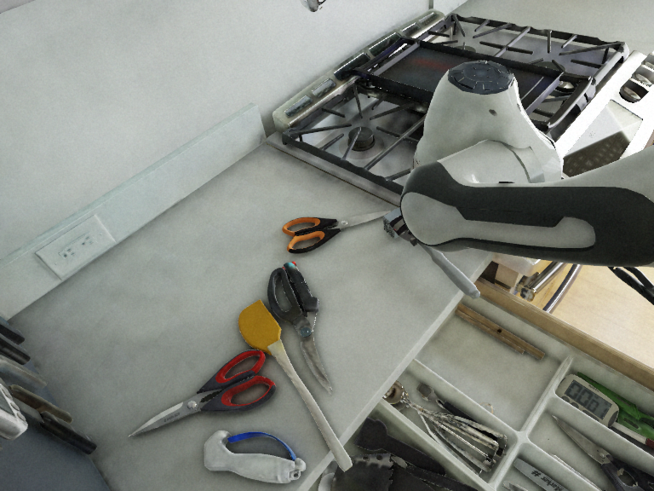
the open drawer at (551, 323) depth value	73 centimetres
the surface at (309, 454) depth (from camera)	57 centimetres
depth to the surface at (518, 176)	43 centimetres
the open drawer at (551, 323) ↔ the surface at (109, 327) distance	78 centimetres
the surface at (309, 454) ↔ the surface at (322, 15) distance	99 centimetres
